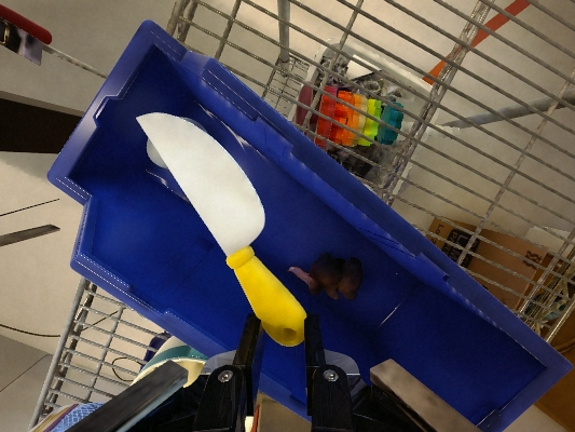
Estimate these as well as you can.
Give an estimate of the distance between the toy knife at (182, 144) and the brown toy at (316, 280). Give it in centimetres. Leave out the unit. 19.0
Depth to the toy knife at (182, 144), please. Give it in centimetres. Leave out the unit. 11.6
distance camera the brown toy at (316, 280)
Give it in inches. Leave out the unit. 10.3
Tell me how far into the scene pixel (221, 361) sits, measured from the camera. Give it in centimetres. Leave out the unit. 10.2
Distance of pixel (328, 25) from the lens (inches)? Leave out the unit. 34.6
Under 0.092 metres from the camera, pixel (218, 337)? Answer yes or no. no
